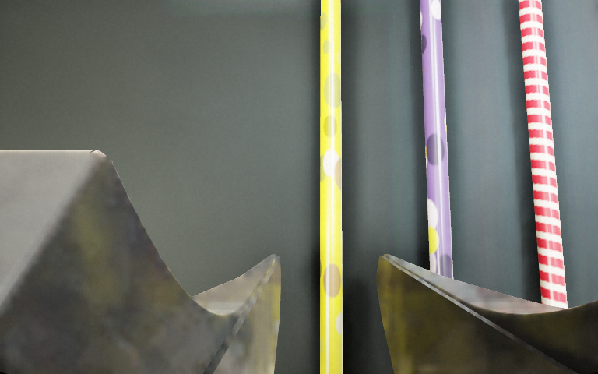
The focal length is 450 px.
distance the surface at (183, 70) to the violet pencil at (437, 180) (cm): 10
depth of the yellow pencil at (333, 296) (cm): 14
the violet pencil at (437, 180) distance from lens (cm): 14
the surface at (428, 71) distance from viewpoint (cm): 15
farther of the surface at (458, 328) and the red striped pencil at (532, 61): red striped pencil at (532, 61)
distance from camera to the surface at (4, 95) (cm): 16
the surface at (294, 81) observed depth (cm): 16
